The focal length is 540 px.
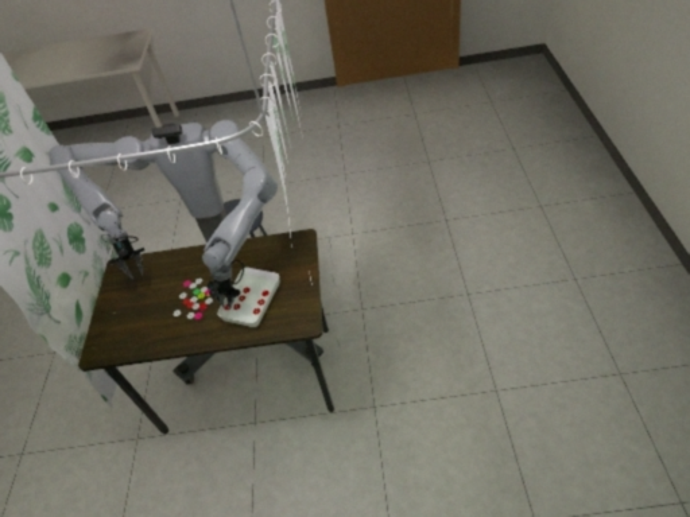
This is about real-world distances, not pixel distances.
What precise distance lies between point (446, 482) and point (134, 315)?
1538 millimetres

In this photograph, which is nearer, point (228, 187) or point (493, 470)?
point (493, 470)

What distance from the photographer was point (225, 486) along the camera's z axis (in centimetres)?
251.4

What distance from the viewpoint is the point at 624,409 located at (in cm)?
251.6

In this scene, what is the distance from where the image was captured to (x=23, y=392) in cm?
299.9

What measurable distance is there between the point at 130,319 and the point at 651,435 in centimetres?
233.4

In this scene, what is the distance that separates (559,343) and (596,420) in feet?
1.382

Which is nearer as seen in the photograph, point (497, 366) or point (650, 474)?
point (650, 474)

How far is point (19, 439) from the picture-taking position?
2.810 m

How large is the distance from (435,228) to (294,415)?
1462 mm

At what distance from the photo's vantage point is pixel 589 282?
300.8cm

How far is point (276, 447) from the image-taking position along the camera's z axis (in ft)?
8.553

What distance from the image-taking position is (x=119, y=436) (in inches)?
108.21

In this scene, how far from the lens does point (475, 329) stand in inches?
114.24

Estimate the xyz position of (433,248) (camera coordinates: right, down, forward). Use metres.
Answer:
(0.538, -0.062, 3.315)

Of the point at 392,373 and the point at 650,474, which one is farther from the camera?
the point at 392,373

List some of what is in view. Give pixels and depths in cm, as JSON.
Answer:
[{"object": "white storage tray", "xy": [266, 282], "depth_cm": 232.1}]

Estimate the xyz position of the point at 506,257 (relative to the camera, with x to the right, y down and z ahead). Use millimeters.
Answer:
(946, -4, 3195)
